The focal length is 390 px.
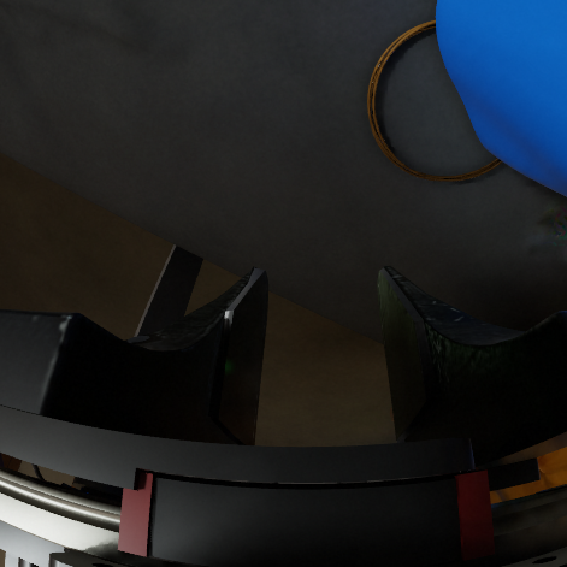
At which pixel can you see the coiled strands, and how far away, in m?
(373, 87), 0.225 m

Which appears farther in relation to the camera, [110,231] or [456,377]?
[110,231]

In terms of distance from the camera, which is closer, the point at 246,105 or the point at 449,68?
the point at 449,68

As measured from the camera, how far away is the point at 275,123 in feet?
0.829

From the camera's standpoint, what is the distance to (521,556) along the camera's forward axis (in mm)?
26

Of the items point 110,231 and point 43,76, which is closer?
point 43,76

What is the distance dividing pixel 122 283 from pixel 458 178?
3.387 ft

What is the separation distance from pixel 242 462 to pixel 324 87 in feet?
0.817

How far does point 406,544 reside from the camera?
25 millimetres

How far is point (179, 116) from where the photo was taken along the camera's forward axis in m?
0.253

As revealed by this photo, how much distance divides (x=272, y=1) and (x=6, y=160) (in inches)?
38.53

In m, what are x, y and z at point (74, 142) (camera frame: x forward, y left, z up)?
(0.287, 0.185, 0.117)

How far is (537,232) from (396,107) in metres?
0.184

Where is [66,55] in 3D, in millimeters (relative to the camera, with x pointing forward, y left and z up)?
(222, 167, 163)

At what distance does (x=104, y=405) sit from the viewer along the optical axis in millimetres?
43

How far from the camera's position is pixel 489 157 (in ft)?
0.827

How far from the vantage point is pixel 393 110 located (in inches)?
9.33

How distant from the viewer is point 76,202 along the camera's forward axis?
2.942 ft
